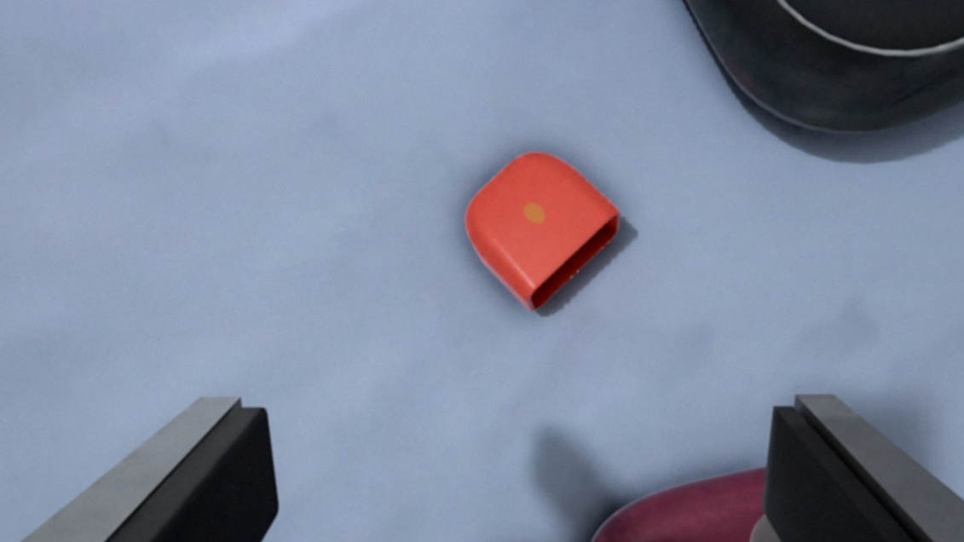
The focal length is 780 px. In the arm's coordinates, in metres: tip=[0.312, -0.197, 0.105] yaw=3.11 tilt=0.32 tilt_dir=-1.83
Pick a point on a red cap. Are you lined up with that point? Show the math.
Red cap: at (524, 252)
Where the gripper would land: (490, 401)
Offset right in the image: about 0.007 m
Offset up in the image: about 0.032 m
Image right, in the arm's axes = (cos(yaw), sin(yaw)) = (cos(3.11), sin(3.11)) = (-1.000, 0.032)
Image up, in the arm's axes = (-sin(yaw), cos(yaw)) = (-0.032, -1.000)
Move = offset right * image right + offset up * image up = 0.007 * (-1.000, 0.032) + 0.032 * (-0.032, -1.000) = (-0.008, -0.032) m
New position = tip + move = (0.312, -0.197) + (-0.008, -0.032) = (0.304, -0.229) m
Length of the move = sqrt((-0.008)^2 + (-0.032)^2) = 0.033 m
Lined up (within 0.02 m)? 0.033 >= 0.02, so no
